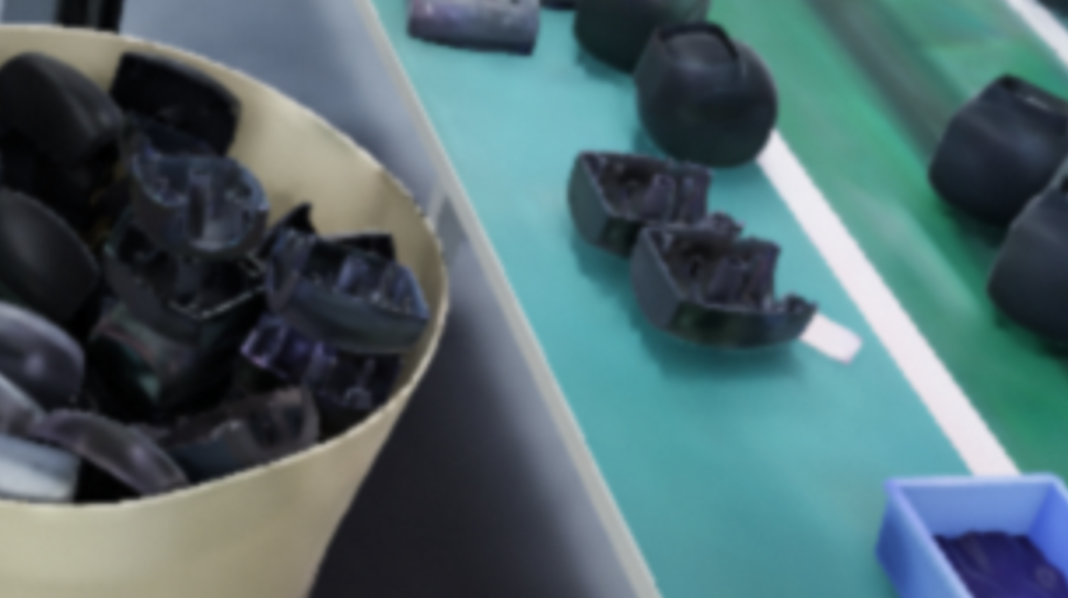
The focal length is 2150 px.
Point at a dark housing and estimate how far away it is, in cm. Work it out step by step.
Pixel: (498, 19)
Endpoints: (403, 1), (538, 13)
Span in the image = sqrt((538 - 403)^2 + (13 - 1)^2) = 136 px
Physical span ≈ 12.6 cm
Distance from the camera = focal length * physical span / span in the image = 2150 * 12.6 / 136 = 199.2 cm
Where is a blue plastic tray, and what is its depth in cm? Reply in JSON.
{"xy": [1020, 498], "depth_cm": 150.6}
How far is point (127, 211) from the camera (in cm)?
193.2
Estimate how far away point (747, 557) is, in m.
1.479
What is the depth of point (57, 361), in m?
1.744
